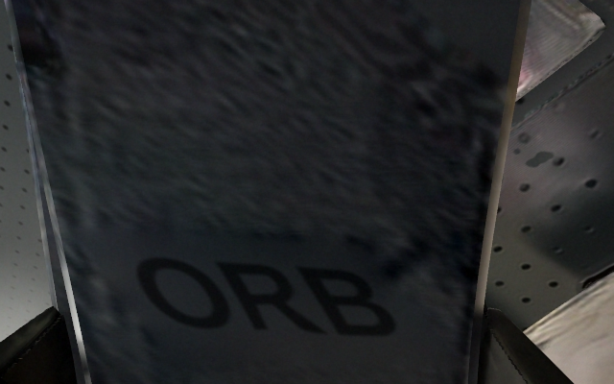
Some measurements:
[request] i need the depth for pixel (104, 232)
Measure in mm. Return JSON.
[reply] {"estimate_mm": 79}
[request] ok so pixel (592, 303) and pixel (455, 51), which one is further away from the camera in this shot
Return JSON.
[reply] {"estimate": "pixel (592, 303)"}
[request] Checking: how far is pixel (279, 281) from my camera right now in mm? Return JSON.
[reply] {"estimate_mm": 83}
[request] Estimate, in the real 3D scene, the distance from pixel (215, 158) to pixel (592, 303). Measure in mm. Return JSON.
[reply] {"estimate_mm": 237}
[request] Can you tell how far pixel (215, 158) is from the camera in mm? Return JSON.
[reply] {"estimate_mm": 75}
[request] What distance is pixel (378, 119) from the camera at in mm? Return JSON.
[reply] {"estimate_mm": 73}
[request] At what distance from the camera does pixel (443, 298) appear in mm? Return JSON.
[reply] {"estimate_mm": 85}
